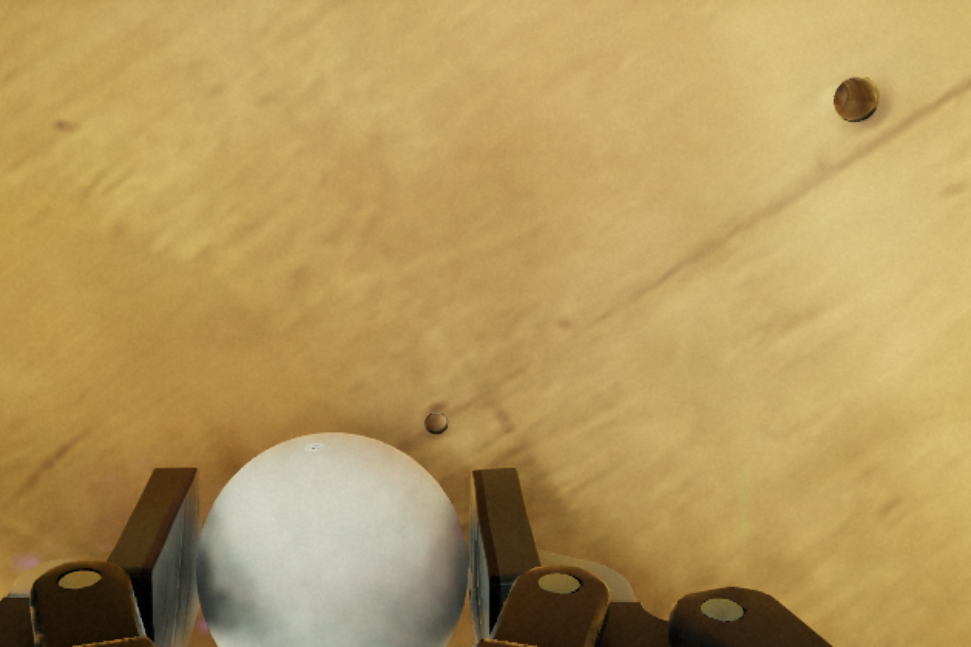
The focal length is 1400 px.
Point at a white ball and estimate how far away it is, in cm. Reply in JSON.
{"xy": [338, 587], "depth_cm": 18.6}
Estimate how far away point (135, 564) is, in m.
0.18
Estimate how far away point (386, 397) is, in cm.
24.7
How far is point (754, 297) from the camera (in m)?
0.24
